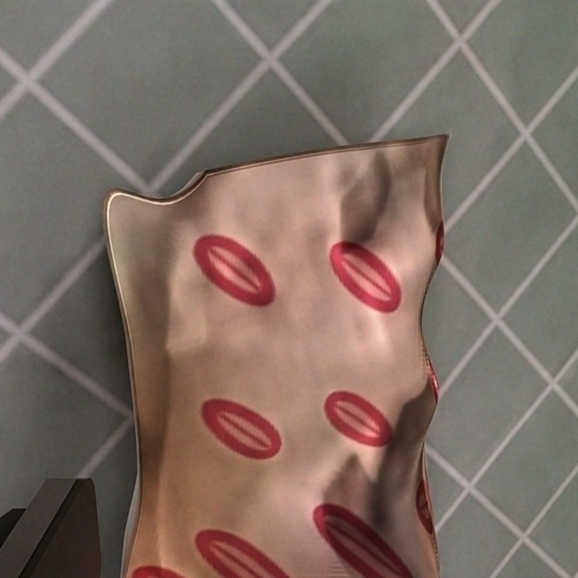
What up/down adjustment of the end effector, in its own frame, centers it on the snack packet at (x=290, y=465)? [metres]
Down by 0.020 m
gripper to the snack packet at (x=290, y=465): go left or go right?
Left
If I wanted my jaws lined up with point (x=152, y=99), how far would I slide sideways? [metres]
Left by 0.047 m
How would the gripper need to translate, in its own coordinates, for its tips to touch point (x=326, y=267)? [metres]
Left by 0.003 m; up by 0.030 m; forward by 0.056 m
